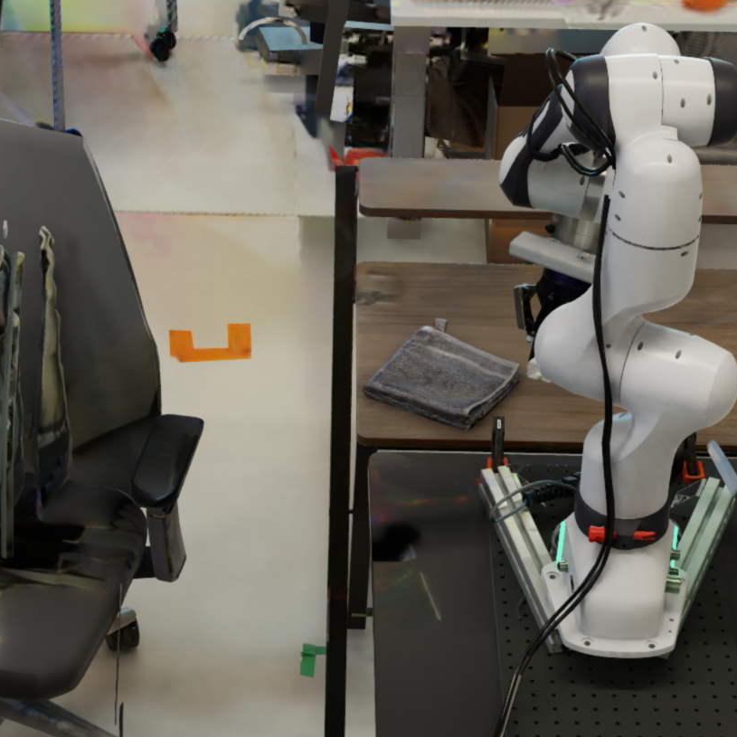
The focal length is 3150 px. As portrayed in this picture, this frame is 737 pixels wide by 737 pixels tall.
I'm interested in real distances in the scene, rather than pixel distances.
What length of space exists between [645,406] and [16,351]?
1053 millimetres

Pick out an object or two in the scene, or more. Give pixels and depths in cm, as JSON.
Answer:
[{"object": "gray towel", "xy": [429, 366], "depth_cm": 451.1}]

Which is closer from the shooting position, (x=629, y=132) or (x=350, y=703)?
(x=629, y=132)

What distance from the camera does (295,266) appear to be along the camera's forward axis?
19.759 feet

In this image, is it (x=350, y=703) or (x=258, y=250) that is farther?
(x=258, y=250)

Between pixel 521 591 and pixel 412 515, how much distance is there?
8.53 inches

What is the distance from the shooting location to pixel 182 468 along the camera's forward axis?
4.435 metres

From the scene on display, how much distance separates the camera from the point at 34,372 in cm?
468.7

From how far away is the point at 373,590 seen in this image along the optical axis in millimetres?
4079

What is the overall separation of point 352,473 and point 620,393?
175.7 cm

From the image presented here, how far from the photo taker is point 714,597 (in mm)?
4068

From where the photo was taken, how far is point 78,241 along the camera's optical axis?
456.7 centimetres

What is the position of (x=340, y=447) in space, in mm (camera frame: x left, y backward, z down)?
(42, -4749, 119)

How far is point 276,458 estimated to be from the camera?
217.78 inches

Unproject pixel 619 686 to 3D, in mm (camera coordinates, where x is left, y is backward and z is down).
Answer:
(-313, -3922, 396)

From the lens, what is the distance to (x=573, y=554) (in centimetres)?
392.7

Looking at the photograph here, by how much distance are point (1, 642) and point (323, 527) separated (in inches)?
42.89

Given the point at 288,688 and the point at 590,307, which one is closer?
the point at 590,307
